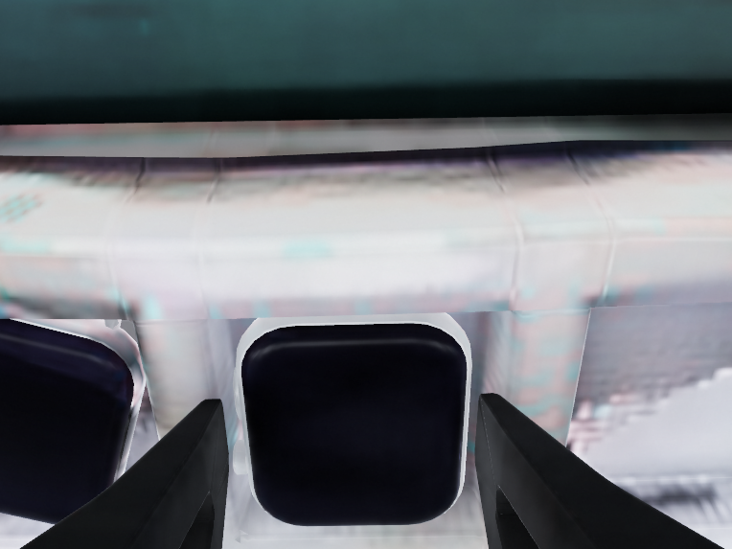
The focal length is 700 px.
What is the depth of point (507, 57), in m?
0.142
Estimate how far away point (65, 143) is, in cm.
14.4
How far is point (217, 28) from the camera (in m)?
0.141
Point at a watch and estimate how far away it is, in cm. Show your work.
Location: (368, 410)
Endpoints: (242, 421), (468, 418)
Size in the image = √((468 - 242)² + (421 - 418)²) = 226 px
Physical size ≈ 3.7 cm
Distance = focal length · physical size / size in the image = 700 · 3.7 / 226 = 11.5 cm
